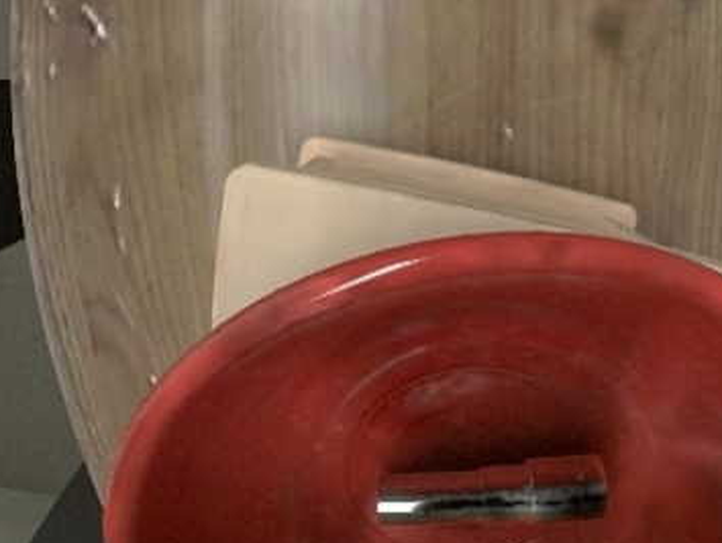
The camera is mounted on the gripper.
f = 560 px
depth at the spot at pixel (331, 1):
0.22 m
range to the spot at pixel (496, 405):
0.14 m
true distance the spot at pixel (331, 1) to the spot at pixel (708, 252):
0.21 m
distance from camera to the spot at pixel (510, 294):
0.11 m
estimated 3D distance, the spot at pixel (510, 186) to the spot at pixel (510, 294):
0.12 m
